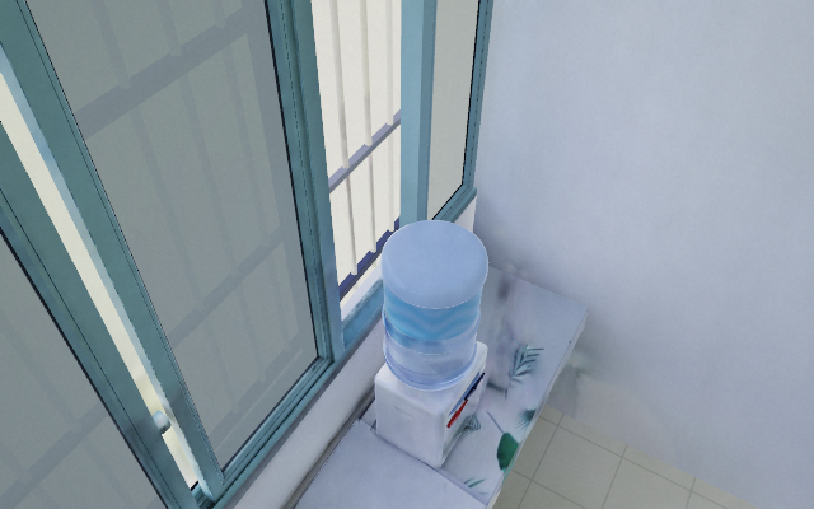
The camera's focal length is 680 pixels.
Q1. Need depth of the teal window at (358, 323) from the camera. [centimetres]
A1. 204cm.

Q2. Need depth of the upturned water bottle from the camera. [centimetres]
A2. 158cm.

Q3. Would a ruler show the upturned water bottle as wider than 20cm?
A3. Yes.

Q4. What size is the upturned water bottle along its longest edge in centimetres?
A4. 46cm.

